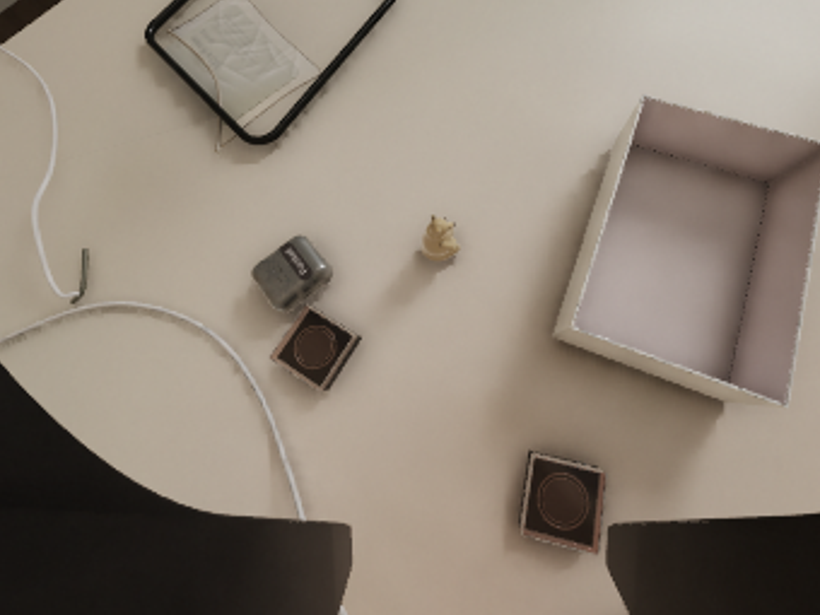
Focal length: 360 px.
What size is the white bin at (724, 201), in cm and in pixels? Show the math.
True span ≈ 17.4 cm
Opposite edges: (668, 380), (736, 118)
Span in pixels = √((736 - 668)² + (380 - 118)²) = 271 px
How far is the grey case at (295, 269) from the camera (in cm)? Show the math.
True span ≈ 4.6 cm
Opposite edges: (265, 293), (320, 252)
Span in pixels = √((320 - 265)² + (293 - 252)²) = 69 px
Depth = focal length × true span / span in pixels = 360 × 4.6 / 69 = 24.0 cm
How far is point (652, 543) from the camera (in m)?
0.073
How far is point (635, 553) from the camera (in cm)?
7.9
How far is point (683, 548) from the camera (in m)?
0.064
